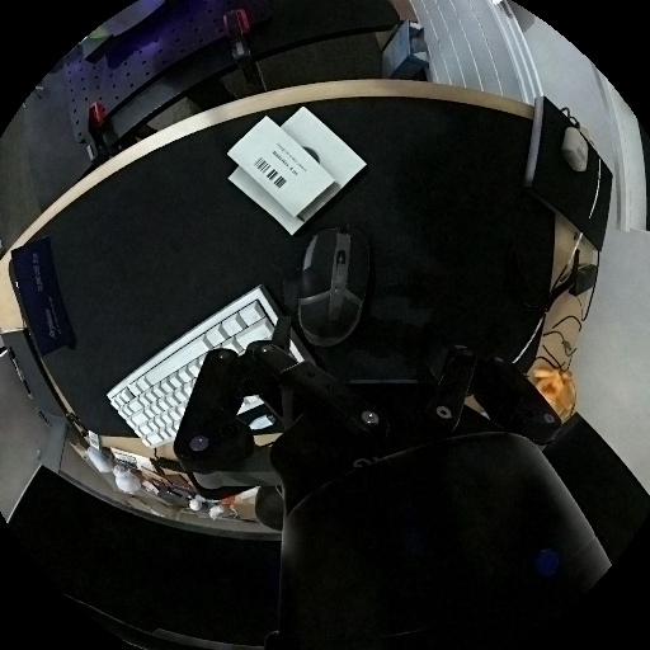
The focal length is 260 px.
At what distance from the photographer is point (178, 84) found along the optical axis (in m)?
0.175

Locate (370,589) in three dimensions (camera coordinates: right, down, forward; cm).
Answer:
(0.6, 3.6, 2.1)

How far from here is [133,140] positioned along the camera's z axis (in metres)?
0.239

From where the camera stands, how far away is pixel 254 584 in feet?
0.879

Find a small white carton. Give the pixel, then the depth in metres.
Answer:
[298,191], 0.199 metres

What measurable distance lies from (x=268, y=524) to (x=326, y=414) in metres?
0.505

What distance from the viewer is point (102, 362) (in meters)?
0.290

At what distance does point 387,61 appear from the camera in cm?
58.0

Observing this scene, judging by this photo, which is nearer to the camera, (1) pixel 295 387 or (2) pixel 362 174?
(1) pixel 295 387

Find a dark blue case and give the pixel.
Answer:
(42, 304)

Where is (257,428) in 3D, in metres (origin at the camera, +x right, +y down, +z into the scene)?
(-0.097, 0.148, 0.340)

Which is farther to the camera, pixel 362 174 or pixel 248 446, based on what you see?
pixel 362 174

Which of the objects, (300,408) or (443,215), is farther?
(443,215)

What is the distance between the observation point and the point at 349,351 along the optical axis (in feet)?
0.990

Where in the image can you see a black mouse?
(325, 269)

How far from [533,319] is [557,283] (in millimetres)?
75

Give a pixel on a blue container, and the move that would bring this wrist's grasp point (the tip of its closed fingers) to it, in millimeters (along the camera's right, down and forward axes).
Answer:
(400, 57), offset (219, -846, 303)

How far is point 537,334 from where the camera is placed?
12.39 inches

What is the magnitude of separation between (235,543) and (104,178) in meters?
0.611

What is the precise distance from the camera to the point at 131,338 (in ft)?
0.908

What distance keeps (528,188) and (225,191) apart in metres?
0.345
